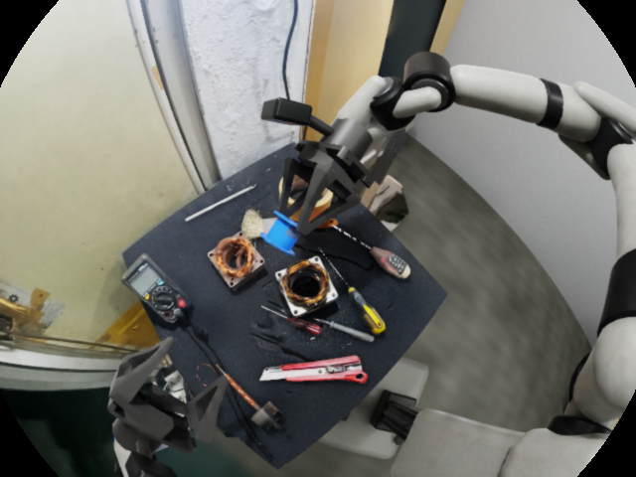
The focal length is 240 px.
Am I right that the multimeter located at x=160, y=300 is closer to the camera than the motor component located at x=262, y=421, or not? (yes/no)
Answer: no
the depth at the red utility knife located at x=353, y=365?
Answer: 363mm
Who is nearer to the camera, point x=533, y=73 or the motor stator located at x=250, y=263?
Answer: the motor stator located at x=250, y=263
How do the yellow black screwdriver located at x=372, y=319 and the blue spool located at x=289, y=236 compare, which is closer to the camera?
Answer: the blue spool
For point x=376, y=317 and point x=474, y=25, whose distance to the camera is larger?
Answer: point x=474, y=25
